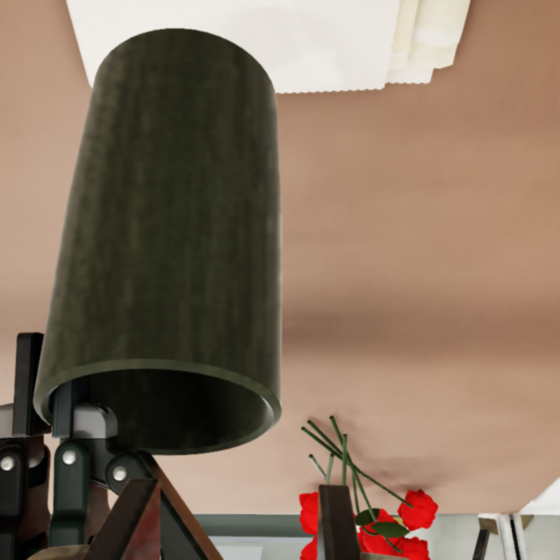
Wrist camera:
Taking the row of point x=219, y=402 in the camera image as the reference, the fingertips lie below it.
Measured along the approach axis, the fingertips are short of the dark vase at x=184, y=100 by 13 cm.
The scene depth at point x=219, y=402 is 29 cm.
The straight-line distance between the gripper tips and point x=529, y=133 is 45 cm.
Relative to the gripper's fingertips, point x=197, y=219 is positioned 2 cm to the left, 7 cm up and 9 cm forward.
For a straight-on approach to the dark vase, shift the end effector 3 cm to the left and 11 cm up.
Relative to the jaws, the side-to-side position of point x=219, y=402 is 2 cm to the left.
